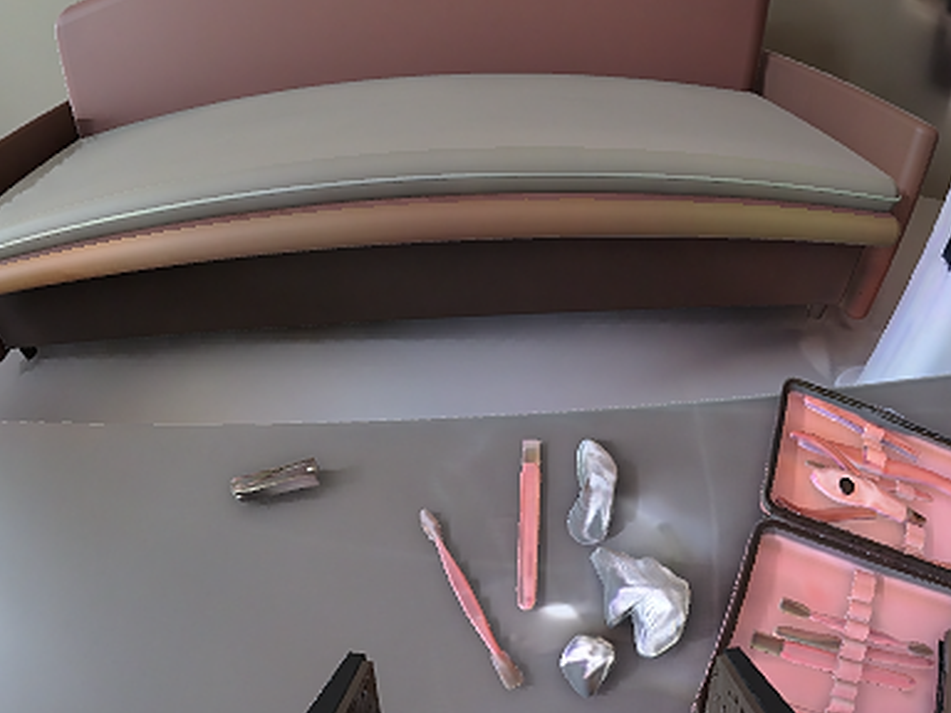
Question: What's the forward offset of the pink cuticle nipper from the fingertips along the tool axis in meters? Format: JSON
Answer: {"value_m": 0.114}

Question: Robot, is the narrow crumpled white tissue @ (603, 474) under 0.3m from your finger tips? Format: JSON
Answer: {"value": true}

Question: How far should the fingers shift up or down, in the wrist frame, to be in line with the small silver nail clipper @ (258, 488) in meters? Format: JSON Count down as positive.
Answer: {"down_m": -0.019}

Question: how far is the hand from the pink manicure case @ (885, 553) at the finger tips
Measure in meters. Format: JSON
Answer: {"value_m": 0.185}

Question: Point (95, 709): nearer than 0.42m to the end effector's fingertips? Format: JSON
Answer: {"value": true}

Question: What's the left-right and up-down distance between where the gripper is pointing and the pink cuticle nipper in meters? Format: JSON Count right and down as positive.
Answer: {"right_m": 0.163, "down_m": -0.012}

